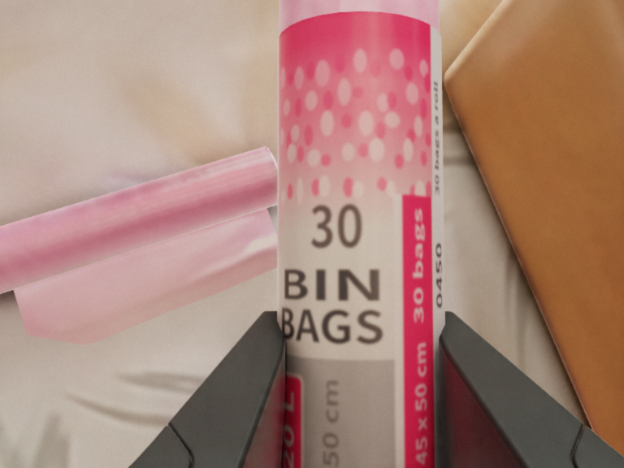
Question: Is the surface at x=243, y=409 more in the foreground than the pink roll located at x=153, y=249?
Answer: Yes

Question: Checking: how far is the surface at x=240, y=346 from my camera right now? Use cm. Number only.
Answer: 9.4

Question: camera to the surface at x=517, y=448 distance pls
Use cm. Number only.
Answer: 7.1

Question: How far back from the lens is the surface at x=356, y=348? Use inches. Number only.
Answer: 3.6

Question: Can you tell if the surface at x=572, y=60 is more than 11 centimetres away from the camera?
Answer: Yes

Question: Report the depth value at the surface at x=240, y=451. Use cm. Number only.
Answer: 7.1

